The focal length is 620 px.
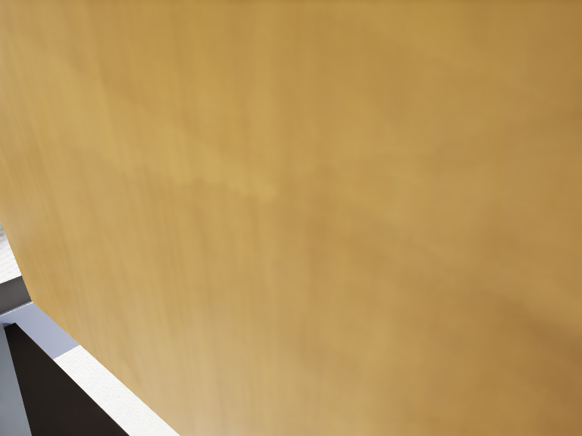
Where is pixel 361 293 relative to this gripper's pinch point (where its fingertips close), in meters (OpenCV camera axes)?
(0.002, -0.003, 0.010)

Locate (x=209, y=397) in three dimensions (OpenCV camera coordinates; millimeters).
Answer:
(-22, 49, 170)

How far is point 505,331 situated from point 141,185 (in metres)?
0.08

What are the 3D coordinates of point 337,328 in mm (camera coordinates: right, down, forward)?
(8, 19, 108)

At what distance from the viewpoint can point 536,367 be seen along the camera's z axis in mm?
81

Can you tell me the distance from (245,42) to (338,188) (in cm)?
2.5

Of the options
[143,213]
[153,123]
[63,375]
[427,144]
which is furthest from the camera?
[63,375]

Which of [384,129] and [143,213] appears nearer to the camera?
[384,129]

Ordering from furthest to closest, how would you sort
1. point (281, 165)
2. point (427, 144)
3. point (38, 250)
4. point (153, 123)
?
point (38, 250), point (153, 123), point (281, 165), point (427, 144)

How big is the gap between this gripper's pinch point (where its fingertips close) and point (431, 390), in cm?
2.1

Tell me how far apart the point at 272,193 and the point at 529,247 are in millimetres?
43

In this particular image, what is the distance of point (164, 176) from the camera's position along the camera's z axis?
0.12m

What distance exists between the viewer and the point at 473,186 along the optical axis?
7.3 centimetres

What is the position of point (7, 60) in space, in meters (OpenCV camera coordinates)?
(-0.068, -0.038, 0.148)

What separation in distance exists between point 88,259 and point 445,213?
130 millimetres

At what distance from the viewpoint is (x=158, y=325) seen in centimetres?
16.9

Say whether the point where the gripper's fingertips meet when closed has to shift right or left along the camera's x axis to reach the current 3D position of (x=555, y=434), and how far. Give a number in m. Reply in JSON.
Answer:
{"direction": "right", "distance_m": 0.027}

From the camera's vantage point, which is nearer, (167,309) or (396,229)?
(396,229)

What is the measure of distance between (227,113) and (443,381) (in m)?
0.05

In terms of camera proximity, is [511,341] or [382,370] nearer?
[511,341]

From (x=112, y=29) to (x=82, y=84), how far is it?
22mm

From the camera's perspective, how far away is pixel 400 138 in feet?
0.25

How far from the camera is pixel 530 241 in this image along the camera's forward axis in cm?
7.1

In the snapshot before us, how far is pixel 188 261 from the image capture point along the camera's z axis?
0.446ft

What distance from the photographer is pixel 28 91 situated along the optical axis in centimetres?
14.9

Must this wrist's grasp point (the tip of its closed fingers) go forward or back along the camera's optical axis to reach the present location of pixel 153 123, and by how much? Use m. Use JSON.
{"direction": "forward", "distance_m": 0.027}

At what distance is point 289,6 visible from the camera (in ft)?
0.26
